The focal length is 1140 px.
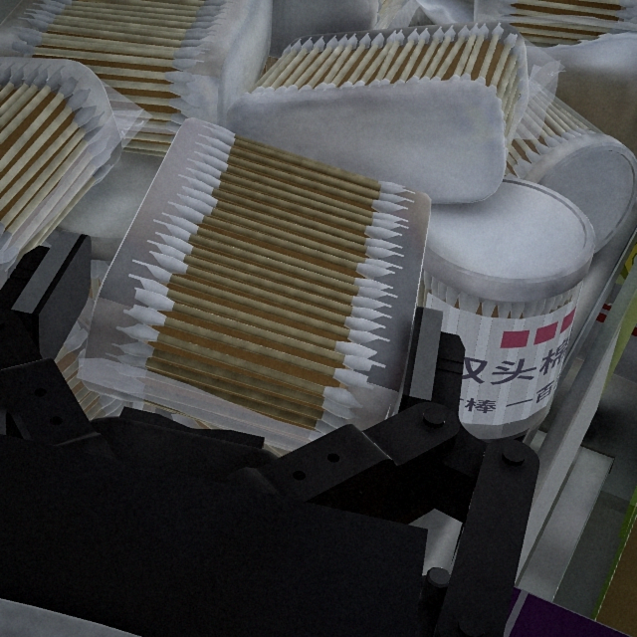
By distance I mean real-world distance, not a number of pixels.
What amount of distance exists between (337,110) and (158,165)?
0.211 ft

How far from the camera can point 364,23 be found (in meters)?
0.423

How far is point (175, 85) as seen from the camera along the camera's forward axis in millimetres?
358

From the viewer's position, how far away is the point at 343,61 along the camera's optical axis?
39.9cm

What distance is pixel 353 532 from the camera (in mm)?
136

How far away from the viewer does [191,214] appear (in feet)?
0.982

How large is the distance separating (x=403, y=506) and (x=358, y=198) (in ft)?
0.340

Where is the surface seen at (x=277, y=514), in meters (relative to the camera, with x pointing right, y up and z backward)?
(-0.005, -0.024, -0.137)

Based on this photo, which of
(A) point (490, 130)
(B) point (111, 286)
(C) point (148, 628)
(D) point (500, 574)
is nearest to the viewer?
(C) point (148, 628)

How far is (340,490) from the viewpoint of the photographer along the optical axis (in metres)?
0.227

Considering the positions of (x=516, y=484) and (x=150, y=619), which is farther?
(x=516, y=484)

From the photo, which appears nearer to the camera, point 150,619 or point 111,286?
point 150,619

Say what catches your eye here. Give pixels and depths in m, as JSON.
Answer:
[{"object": "swab pack", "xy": [245, 263], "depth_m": 0.291}]

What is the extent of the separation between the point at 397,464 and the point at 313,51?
0.215m

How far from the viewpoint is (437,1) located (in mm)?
561

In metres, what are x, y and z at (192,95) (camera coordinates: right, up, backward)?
(-0.040, 0.070, -0.358)

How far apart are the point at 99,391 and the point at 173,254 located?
0.040m

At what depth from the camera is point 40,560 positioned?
127 mm
